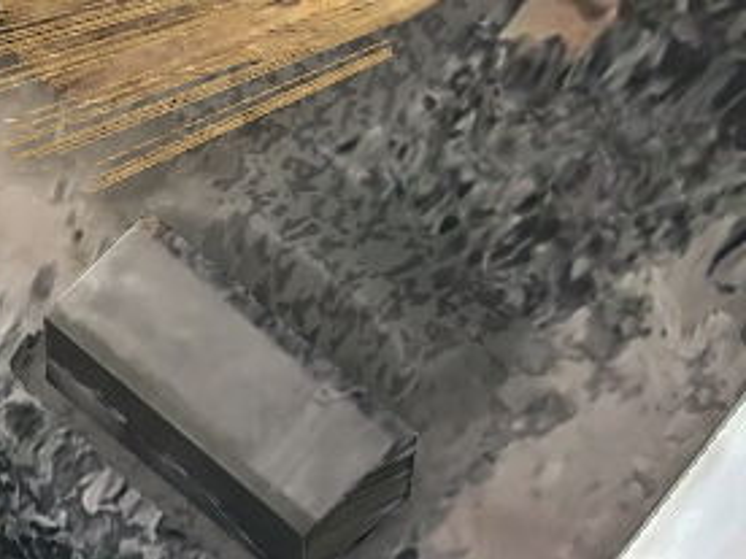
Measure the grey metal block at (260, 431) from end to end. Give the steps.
Actual size ≈ 21.2 cm
Edges: (80, 278), (375, 528)
Size in pixels = sqrt((375 - 80)^2 + (528 - 278)^2) = 387 px
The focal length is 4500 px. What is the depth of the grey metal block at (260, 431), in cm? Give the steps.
Distance = focal length * actual size / size in pixels = 4500 * 21.2 / 387 = 246.5 cm
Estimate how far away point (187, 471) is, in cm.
247.4
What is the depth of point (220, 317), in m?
2.46
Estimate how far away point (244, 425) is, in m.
2.44
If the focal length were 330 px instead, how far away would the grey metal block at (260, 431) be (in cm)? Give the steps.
Distance = focal length * actual size / size in pixels = 330 * 21.2 / 387 = 18.1 cm
